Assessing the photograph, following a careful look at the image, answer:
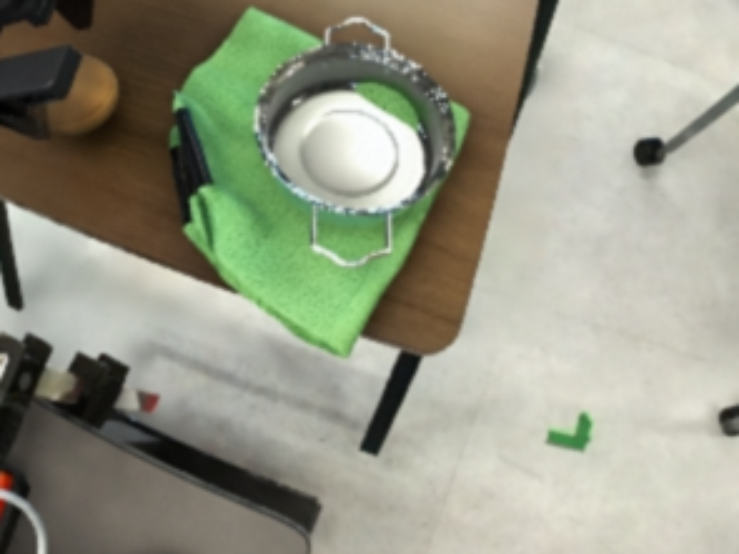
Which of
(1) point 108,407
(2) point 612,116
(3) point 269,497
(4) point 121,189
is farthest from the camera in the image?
(2) point 612,116

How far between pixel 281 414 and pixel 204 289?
24.7 centimetres

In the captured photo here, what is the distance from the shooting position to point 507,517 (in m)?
0.968

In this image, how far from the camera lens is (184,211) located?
304 mm

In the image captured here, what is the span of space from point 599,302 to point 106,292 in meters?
0.860

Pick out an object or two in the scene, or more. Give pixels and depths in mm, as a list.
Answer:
- silver metal pot [377,164]: 322 mm

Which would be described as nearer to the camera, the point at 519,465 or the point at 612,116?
the point at 519,465

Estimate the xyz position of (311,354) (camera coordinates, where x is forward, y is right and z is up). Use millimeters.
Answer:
(1018, -93, -128)

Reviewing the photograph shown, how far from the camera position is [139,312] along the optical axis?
1.018 metres

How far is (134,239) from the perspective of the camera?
1.054ft

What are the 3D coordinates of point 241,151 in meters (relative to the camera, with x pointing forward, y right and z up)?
(0.327, -0.069, 0.067)

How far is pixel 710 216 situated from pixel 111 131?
1.129 meters

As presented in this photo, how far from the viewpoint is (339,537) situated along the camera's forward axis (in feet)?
3.116

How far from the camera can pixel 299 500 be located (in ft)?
3.080

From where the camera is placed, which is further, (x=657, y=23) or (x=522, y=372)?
(x=657, y=23)

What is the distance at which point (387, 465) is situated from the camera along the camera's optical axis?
98.2 centimetres

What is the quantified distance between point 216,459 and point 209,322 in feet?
0.756

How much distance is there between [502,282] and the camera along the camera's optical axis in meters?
1.062
